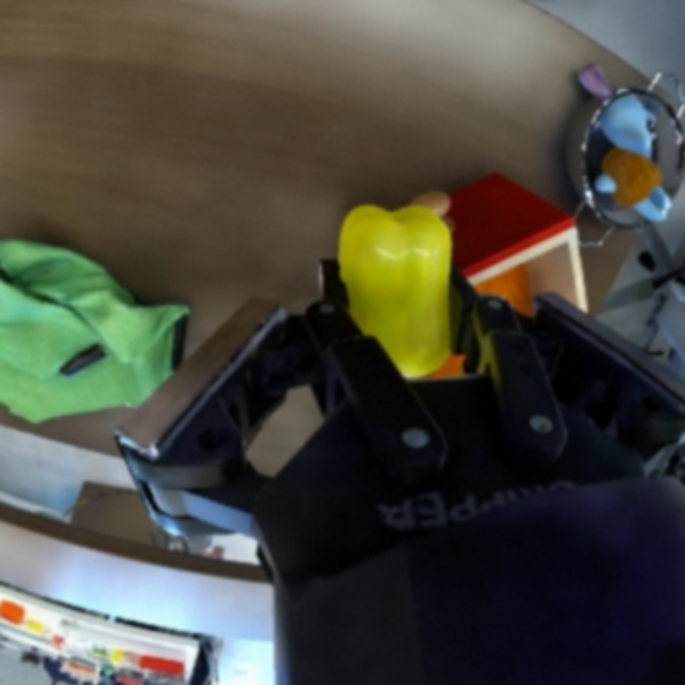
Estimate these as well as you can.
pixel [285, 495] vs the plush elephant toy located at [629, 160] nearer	pixel [285, 495]
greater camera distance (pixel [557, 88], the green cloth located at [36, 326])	green cloth located at [36, 326]
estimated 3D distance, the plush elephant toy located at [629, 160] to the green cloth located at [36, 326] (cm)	43.4
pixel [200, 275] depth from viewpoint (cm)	28.7
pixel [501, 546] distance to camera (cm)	4.1
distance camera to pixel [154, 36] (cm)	19.8
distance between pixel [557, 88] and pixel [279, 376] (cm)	26.3
